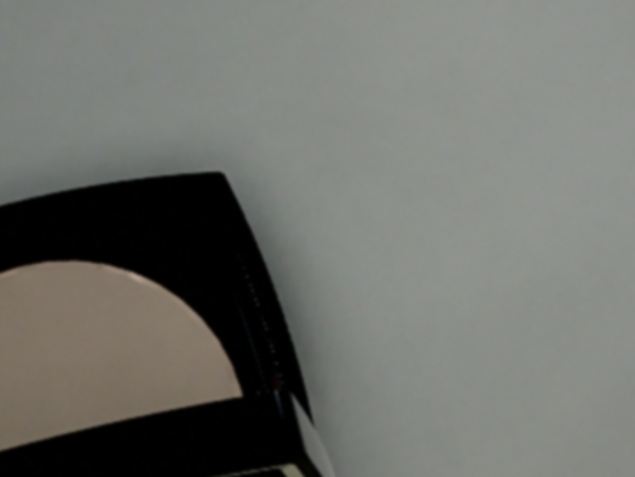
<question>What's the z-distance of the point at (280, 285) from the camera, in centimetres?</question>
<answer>approx. 48.7 cm</answer>
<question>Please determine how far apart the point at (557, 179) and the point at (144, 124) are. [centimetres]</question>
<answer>approx. 5.9 cm</answer>
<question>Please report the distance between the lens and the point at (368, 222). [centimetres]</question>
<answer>approx. 48.8 cm</answer>
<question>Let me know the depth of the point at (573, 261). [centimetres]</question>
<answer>approx. 48.6 cm</answer>
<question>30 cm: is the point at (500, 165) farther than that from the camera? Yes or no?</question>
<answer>yes</answer>
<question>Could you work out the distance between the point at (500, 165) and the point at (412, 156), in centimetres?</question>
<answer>approx. 1.3 cm</answer>
